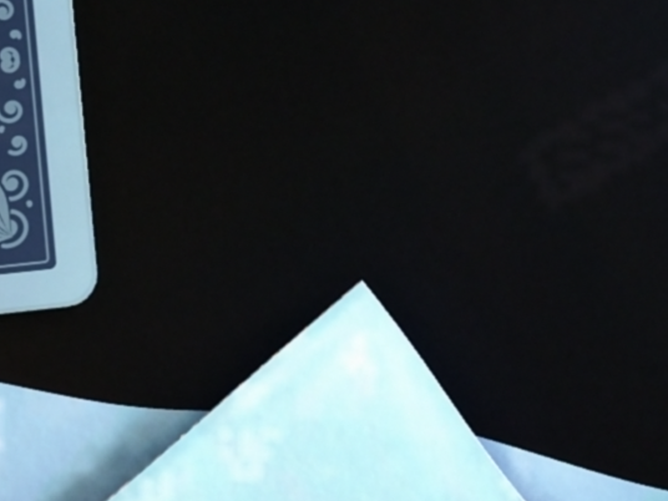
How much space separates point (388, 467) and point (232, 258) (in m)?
0.033

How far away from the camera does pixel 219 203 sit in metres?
0.171

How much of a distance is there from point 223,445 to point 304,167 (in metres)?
0.037

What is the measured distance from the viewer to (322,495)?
0.159 meters

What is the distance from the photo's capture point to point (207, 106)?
0.566ft

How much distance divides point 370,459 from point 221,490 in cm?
1.8

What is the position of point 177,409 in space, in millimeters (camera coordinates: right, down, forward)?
(-19, 20, 168)

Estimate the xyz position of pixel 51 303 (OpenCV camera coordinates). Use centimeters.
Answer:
(-3.5, 0.6, 16.7)

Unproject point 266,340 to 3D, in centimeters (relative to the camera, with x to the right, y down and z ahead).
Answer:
(-0.8, 1.1, 17.0)

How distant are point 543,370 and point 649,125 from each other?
0.035 metres

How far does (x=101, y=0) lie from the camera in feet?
0.568

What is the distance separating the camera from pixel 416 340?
0.559 ft

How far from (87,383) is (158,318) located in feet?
0.038

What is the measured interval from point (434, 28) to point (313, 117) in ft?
0.064

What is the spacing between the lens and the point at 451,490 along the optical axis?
0.526 feet

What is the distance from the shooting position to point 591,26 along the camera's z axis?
0.176 metres

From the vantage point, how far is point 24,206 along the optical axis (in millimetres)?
168

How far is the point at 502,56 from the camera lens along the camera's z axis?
0.574 ft
